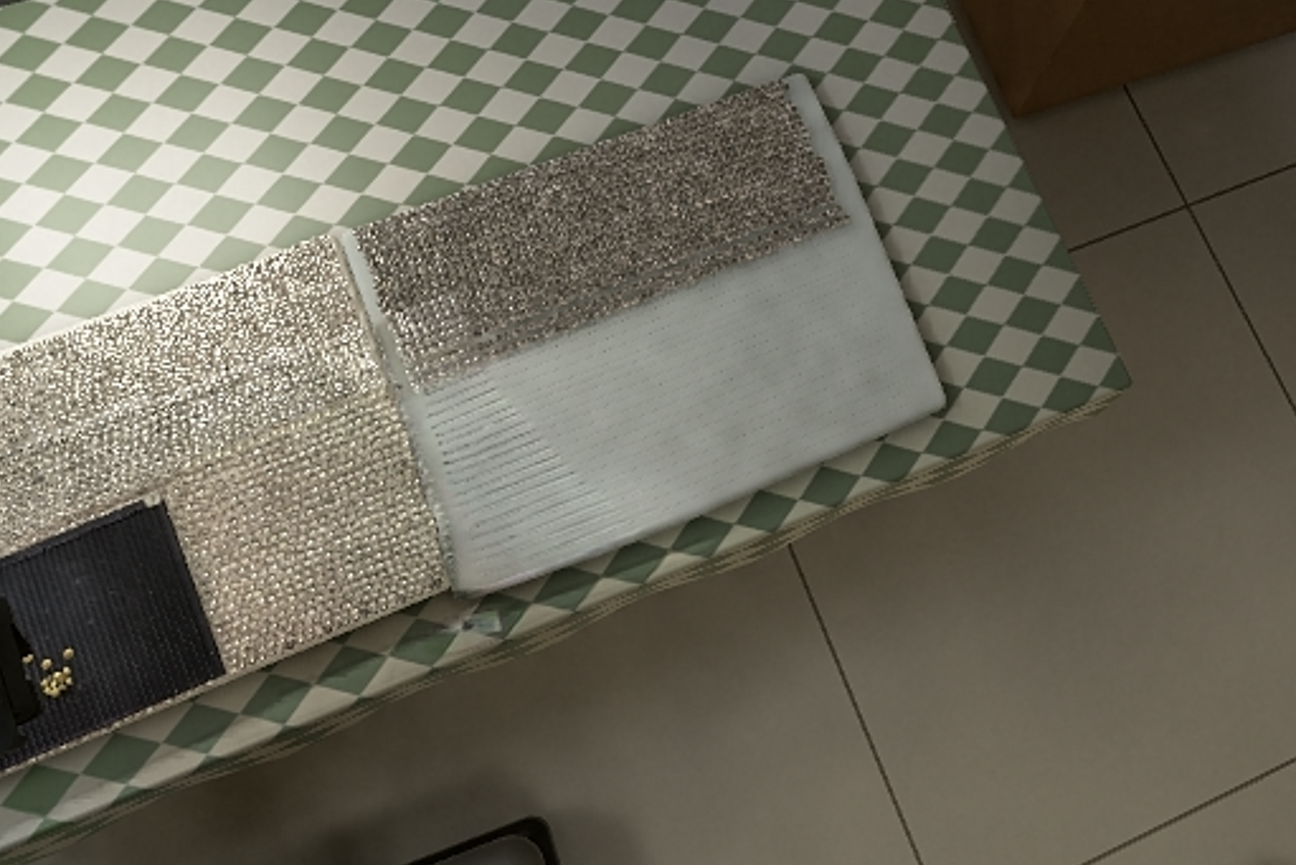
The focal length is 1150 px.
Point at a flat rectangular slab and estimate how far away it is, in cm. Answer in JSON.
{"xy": [637, 280], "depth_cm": 93.7}
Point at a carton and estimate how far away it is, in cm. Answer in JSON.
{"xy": [1074, 46], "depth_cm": 165.0}
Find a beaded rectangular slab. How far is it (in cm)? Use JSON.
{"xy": [313, 478], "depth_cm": 86.7}
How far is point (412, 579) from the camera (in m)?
0.854
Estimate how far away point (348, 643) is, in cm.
85.8
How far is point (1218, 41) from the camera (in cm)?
185.1
